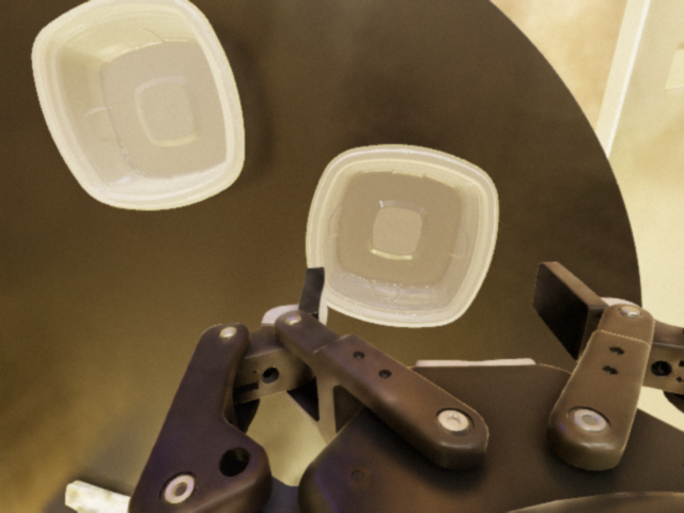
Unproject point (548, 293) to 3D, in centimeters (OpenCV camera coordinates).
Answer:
(7.9, 1.4, 14.7)

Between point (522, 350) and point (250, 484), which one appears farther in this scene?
point (522, 350)

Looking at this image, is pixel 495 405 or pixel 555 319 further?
pixel 555 319

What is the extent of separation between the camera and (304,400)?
0.115 meters

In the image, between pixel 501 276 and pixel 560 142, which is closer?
pixel 560 142

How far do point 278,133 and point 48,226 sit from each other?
297 mm

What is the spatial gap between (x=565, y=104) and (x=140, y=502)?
42.7 centimetres

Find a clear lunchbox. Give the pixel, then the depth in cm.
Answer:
[161, 113], 38.5 cm

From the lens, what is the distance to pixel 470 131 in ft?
1.235

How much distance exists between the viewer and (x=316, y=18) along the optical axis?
0.357 m

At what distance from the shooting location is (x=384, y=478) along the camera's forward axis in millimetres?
70

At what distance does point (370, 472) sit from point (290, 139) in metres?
0.365

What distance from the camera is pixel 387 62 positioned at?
1.193 feet

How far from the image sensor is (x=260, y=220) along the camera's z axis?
0.423 m

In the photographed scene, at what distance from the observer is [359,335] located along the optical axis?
45.8cm

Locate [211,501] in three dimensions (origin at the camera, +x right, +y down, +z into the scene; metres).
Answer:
(-0.022, 0.042, 0.065)

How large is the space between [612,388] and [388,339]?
0.383m

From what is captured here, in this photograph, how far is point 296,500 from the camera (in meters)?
0.074
